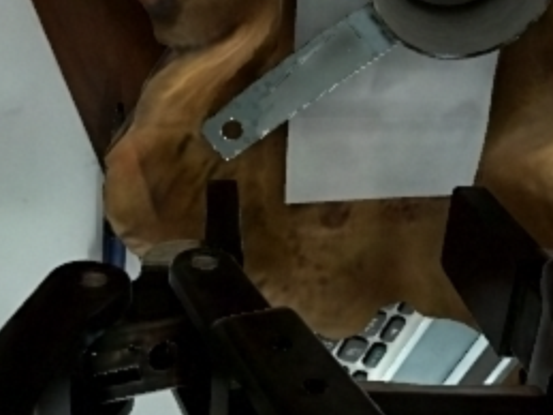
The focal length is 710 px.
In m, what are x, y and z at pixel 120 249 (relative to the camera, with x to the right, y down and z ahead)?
(-0.066, 0.017, 0.292)

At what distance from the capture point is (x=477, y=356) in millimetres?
345

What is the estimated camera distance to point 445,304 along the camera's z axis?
28.6 cm

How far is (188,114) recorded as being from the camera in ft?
0.771

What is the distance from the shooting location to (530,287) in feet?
0.444

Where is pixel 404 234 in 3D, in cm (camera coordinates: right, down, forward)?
(4.7, 1.0, 27.7)

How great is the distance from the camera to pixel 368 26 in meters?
0.222

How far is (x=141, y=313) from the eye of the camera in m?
0.116

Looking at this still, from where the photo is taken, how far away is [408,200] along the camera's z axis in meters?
0.277

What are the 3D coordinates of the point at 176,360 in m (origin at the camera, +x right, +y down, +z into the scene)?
(-0.017, 0.026, 0.121)

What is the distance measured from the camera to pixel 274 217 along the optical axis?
0.259 metres

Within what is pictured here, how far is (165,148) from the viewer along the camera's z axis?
23.6cm
